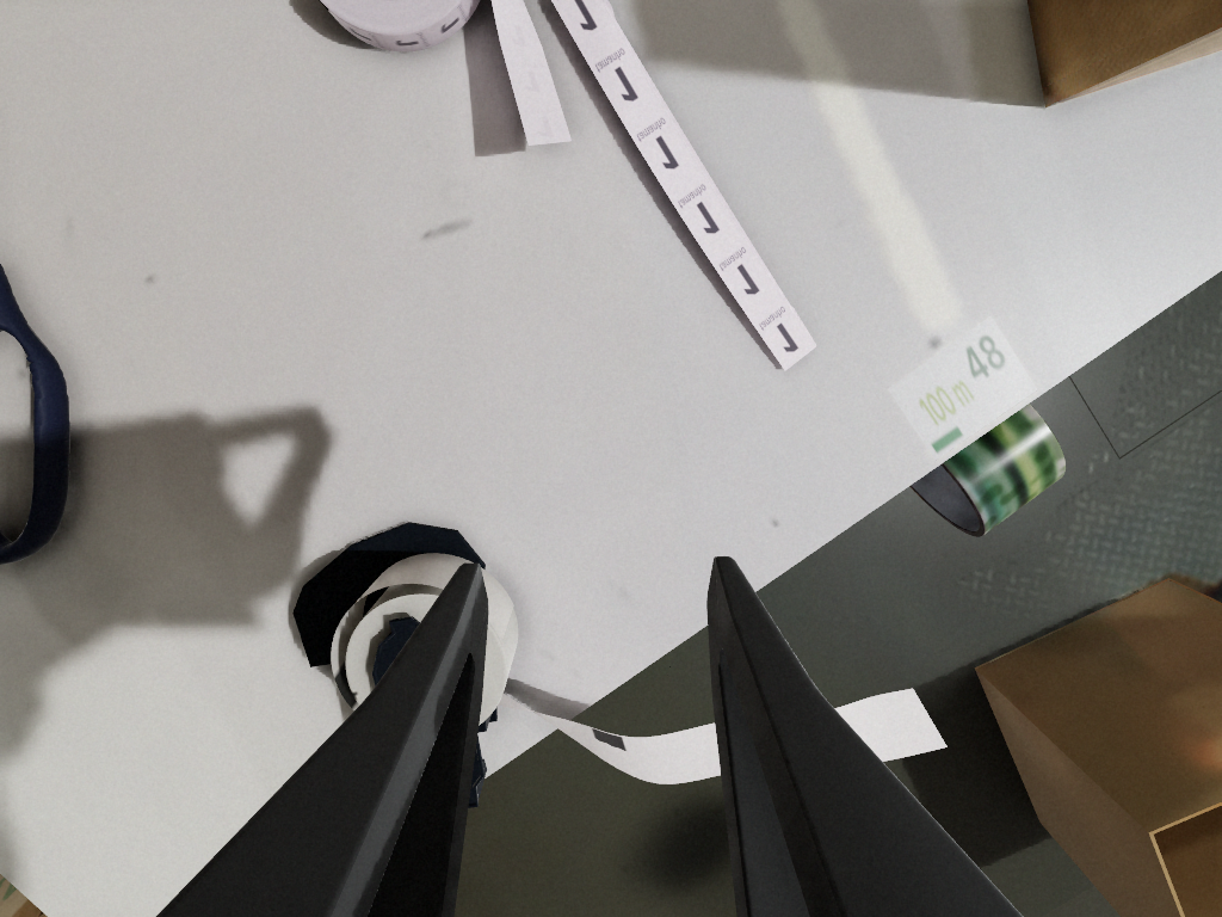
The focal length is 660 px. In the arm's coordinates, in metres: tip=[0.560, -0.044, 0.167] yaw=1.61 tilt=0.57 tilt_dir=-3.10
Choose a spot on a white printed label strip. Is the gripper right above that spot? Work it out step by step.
White printed label strip: at (678, 185)
Where the gripper would land: (603, 442)
Error right in the picture ≈ 0.027 m
Error up in the picture ≈ 0.093 m
Picture right, in the arm's axes = (cos(yaw), sin(yaw)) = (cos(1.61), sin(1.61)) = (-0.039, 0.999)
Picture up, in the arm's axes = (-sin(yaw), cos(yaw)) = (-0.999, -0.039)
Move = error right * picture right + error up * picture up = 0.027 * (-0.039, 0.999) + 0.093 * (-0.999, -0.039) = (-0.094, 0.023) m
Target = tip + move = (0.560, -0.044) + (-0.094, 0.023) = (0.466, -0.021) m
Distance to move = sqrt((-0.094)^2 + 0.023^2) = 0.097 m
Lined up (within 0.02 m)? 0.097 >= 0.02, so no
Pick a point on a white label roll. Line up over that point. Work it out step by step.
White label roll: at (524, 48)
Where the gripper would land: (603, 442)
Error right in the picture ≈ -0.026 m
Error up in the picture ≈ 0.135 m
Picture right, in the arm's axes = (cos(yaw), sin(yaw)) = (cos(1.61), sin(1.61)) = (-0.039, 0.999)
Picture up, in the arm's axes = (-sin(yaw), cos(yaw)) = (-0.999, -0.039)
Move = error right * picture right + error up * picture up = -0.026 * (-0.039, 0.999) + 0.135 * (-0.999, -0.039) = (-0.134, -0.031) m
Target = tip + move = (0.560, -0.044) + (-0.134, -0.031) = (0.426, -0.075) m
Distance to move = sqrt((-0.134)^2 + (-0.031)^2) = 0.138 m
Lined up before moving (within 0.02 m)? 0.138 >= 0.02, so no
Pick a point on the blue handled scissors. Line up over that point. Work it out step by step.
Blue handled scissors: at (38, 529)
Where the gripper would land: (603, 442)
Error right in the picture ≈ -0.214 m
Error up in the picture ≈ -0.032 m
Picture right, in the arm's axes = (cos(yaw), sin(yaw)) = (cos(1.61), sin(1.61)) = (-0.039, 0.999)
Picture up, in the arm's axes = (-sin(yaw), cos(yaw)) = (-0.999, -0.039)
Move = error right * picture right + error up * picture up = -0.214 * (-0.039, 0.999) + (-0.032) * (-0.999, -0.039) = (0.040, -0.213) m
Target = tip + move = (0.560, -0.044) + (0.040, -0.213) = (0.600, -0.257) m
Distance to move = sqrt(0.040^2 + (-0.213)^2) = 0.217 m
Lined up before moving (within 0.02 m)? 0.217 >= 0.02, so no
